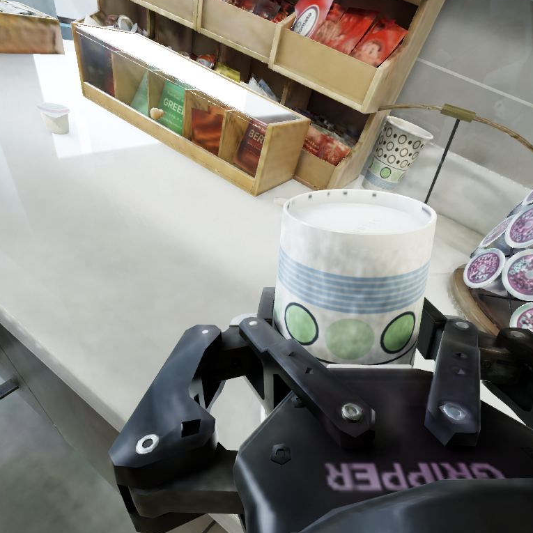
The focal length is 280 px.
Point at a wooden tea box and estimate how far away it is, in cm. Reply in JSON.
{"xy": [244, 120], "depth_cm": 35.1}
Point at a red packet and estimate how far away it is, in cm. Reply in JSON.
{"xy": [389, 40], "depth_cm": 35.8}
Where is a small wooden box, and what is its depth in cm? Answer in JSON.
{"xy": [10, 28], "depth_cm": 49.4}
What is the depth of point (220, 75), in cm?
44.6
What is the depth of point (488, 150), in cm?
49.7
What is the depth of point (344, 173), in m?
0.472
